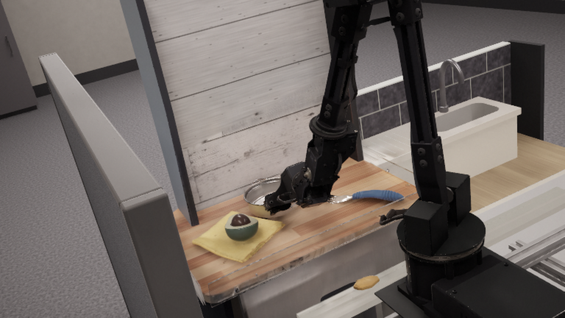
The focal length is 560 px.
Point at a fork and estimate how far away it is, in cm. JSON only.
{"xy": [393, 196], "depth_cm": 90.5}
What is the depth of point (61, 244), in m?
2.263
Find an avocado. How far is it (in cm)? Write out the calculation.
Location: (241, 224)
Edge pixels: (236, 240), (246, 215)
Apparent span = sqrt((246 - 236)^2 + (240 - 215)^2) = 27 px
Actual span: about 4.3 cm
Distance = focal length * actual span / apparent span = 560 * 4.3 / 27 = 89.2 cm
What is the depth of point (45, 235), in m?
2.358
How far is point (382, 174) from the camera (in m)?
1.009
